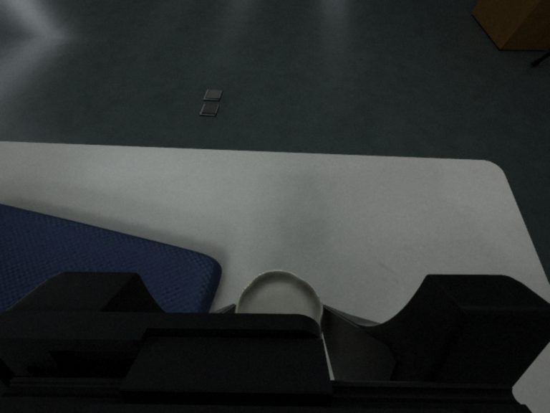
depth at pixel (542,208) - 119 centimetres
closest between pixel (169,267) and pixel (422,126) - pixel (169,267)
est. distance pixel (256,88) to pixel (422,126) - 117 centimetres
